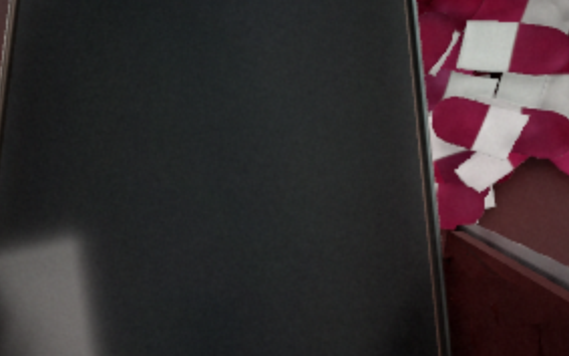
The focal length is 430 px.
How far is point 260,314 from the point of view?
69mm

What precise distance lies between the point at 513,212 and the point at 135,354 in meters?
0.252

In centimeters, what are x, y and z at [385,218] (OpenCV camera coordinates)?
(1.6, 0.7, 7.8)

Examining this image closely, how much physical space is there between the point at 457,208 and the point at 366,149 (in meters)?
0.189

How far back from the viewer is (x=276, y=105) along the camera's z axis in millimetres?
82

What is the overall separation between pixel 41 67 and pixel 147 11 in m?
0.023

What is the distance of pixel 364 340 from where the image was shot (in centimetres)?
7.0

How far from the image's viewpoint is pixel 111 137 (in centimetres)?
7.5

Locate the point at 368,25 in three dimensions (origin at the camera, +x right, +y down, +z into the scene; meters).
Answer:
(0.015, -0.028, 0.090)

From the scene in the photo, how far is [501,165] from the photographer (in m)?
0.258

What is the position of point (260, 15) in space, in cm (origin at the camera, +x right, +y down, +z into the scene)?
(-0.6, -3.1, 8.7)

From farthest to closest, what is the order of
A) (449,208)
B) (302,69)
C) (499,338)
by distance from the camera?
(449,208)
(302,69)
(499,338)

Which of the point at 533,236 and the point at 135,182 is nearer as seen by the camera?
the point at 135,182

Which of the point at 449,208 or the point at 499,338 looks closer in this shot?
the point at 499,338

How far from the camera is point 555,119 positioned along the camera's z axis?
0.258 metres

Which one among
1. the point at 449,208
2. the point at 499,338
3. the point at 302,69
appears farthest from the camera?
the point at 449,208

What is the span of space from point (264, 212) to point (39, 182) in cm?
4.0

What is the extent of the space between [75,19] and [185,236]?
0.158 feet

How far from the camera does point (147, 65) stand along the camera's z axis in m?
0.081

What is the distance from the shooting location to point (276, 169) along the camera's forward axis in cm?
7.8

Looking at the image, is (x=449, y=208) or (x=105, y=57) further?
(x=449, y=208)

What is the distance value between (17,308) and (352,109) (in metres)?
0.068

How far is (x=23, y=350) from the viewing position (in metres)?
0.061
